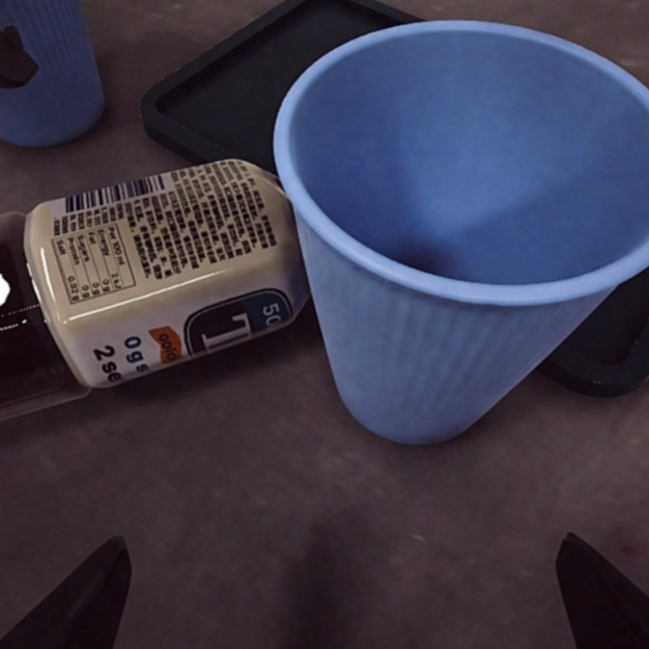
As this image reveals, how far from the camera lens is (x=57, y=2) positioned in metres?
0.226

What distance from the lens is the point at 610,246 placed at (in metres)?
0.127

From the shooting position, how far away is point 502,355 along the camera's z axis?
4.49 inches

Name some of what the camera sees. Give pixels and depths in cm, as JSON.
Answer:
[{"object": "blue cup", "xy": [509, 182], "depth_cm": 15.9}]

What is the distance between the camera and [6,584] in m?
0.167

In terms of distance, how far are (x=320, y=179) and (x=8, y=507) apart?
0.146 m

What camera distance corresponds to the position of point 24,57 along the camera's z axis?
3.87 inches

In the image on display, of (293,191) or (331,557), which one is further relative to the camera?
(331,557)

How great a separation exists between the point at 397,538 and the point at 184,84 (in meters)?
0.244

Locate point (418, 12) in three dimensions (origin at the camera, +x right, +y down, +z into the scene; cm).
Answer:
(5.8, -19.1, 33.6)

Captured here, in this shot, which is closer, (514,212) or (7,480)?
(514,212)

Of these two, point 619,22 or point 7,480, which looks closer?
point 7,480

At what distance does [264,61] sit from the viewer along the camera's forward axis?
0.990ft

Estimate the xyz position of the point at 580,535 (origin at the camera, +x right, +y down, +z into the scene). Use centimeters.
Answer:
(8.1, 6.7, 17.3)

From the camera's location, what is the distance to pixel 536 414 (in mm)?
195

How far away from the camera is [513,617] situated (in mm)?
161

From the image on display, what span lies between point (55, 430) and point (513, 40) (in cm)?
18.6
